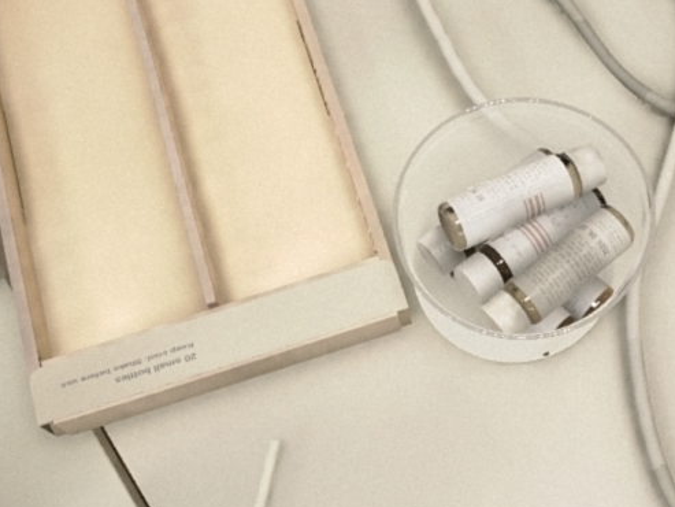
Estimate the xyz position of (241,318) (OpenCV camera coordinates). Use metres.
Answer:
(-0.045, 0.031, 0.532)

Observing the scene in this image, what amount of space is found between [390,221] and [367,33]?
0.114 metres

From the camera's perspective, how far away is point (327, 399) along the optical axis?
542 mm

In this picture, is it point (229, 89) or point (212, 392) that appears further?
point (229, 89)

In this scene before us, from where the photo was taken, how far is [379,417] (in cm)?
53.6

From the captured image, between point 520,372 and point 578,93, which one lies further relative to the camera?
point 578,93

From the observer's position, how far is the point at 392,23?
61.5 cm

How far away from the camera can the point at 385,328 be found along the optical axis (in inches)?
21.17

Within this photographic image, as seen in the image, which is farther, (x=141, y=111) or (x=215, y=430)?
(x=141, y=111)

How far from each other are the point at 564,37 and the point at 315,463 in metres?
0.265

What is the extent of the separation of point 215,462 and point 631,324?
0.208 metres

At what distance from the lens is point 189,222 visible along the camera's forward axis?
21.87 inches

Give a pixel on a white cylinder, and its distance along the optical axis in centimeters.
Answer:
(534,295), 49.2 centimeters

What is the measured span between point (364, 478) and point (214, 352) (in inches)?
3.64

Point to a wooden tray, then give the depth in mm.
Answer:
[166, 271], 573 mm

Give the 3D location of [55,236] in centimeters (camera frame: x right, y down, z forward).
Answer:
(-14.6, -0.9, 58.7)

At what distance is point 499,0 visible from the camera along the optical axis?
613 mm

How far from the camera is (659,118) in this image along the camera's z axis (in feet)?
1.894

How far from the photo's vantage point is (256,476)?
53.2 cm
